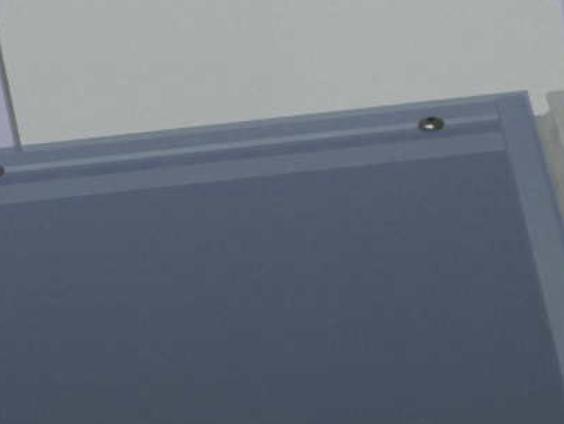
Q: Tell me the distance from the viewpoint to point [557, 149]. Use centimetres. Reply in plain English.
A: I'd say 62.6 cm.
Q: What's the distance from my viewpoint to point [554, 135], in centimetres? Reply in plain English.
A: Depth: 63.6 cm.
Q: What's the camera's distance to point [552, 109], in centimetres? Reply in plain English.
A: Point [552, 109] sits about 63.9 cm away.
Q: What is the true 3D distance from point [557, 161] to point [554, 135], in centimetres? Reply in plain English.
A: Best guess: 2.0 cm.
